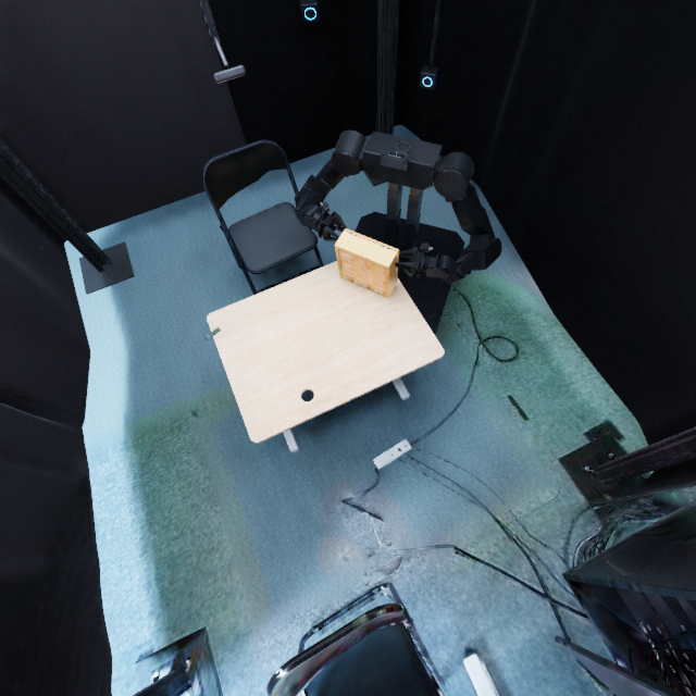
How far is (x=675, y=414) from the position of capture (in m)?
1.627

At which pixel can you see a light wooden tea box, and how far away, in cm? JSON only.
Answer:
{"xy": [359, 263], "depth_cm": 159.0}

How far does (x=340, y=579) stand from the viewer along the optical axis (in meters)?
1.801

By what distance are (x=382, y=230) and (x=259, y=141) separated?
0.790m

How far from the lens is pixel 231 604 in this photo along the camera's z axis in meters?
1.782

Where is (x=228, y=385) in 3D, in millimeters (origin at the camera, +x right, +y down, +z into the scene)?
(-644, 203, 2229)

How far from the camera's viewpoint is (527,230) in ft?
6.986

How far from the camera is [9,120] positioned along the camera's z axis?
6.306 ft

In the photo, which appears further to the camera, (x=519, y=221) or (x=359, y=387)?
(x=519, y=221)

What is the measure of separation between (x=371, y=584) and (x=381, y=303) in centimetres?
120.9

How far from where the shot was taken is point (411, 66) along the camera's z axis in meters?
2.436

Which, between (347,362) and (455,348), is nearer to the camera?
(347,362)

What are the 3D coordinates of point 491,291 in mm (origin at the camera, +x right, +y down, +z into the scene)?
(831, -325, 2396)

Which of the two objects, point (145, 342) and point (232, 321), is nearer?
point (232, 321)

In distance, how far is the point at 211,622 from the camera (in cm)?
175.6

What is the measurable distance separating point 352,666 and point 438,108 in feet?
8.908

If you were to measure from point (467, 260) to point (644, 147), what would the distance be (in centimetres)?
64.8

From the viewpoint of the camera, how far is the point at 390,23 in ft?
6.814
